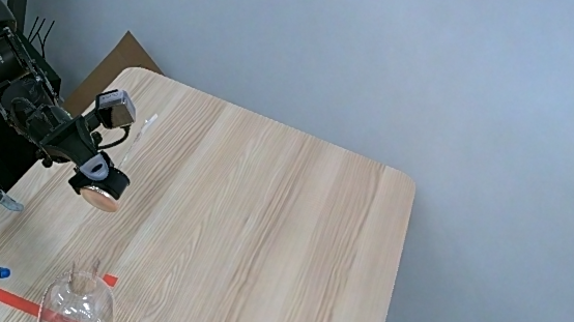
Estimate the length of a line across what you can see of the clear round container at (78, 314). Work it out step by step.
Actual size ≈ 9.2 cm
Edges: (43, 296), (115, 314)
Size in pixels = √((115 − 43)² + (314 − 296)²) = 74 px
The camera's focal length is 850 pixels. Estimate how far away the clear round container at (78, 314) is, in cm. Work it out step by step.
Depth = focal length × actual size ÷ size in pixels = 850 × 9.2 ÷ 74 = 105.7 cm
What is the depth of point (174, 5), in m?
2.08
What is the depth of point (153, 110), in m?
1.56
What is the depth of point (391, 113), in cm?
163.2
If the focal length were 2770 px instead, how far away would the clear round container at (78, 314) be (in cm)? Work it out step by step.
Depth = focal length × actual size ÷ size in pixels = 2770 × 9.2 ÷ 74 = 344.4 cm
